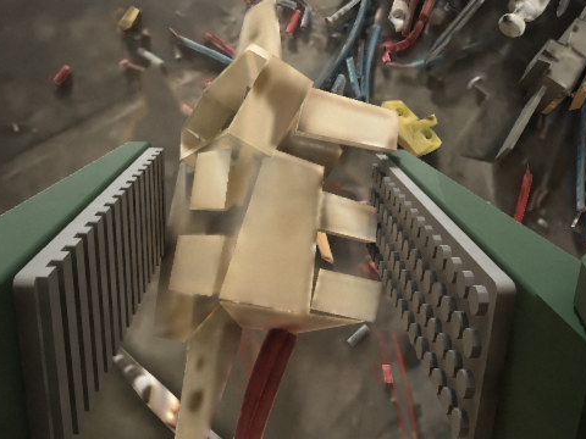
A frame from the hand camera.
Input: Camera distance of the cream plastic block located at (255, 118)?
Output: about 3.9 inches
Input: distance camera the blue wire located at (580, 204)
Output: about 10.2 inches
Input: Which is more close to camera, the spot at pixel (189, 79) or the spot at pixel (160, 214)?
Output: the spot at pixel (160, 214)
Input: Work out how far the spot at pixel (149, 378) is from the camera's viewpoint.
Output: about 9.8 inches
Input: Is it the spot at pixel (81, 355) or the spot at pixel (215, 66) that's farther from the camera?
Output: the spot at pixel (215, 66)
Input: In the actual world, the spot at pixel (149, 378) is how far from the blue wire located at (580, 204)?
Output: about 8.3 inches
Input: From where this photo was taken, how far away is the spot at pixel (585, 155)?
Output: about 10.4 inches
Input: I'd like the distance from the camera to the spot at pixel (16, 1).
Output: about 11.6 inches
